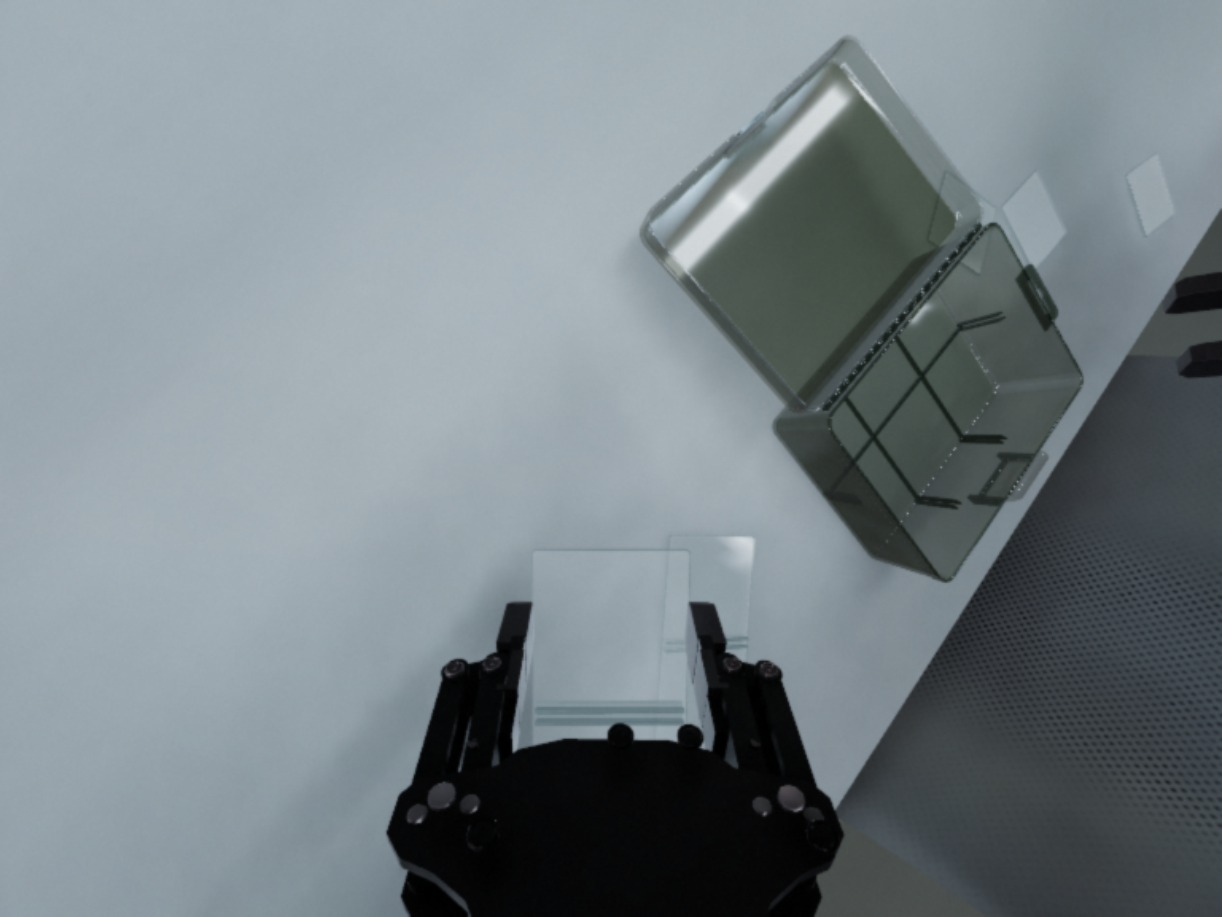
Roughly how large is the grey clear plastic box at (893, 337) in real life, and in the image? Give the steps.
Actual size ≈ 24.5 cm
Endpoints: (737, 133), (1018, 499)
Size in pixels = sqrt((1018 - 737)^2 + (499 - 133)^2) = 461 px
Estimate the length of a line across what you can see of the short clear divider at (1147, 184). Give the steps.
Actual size ≈ 5.2 cm
Endpoints: (1141, 162), (1160, 225)
Size in pixels = sqrt((1160 - 1141)^2 + (225 - 162)^2) = 66 px
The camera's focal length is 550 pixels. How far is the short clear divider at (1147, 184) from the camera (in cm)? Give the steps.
Depth = focal length * actual size / size in pixels = 550 * 5.2 / 66 = 43.3 cm
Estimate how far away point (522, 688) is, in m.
0.153
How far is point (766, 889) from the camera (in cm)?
10.0
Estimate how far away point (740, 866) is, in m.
0.103
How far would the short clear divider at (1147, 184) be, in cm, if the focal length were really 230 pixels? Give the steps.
Depth = focal length * actual size / size in pixels = 230 * 5.2 / 66 = 18.1 cm
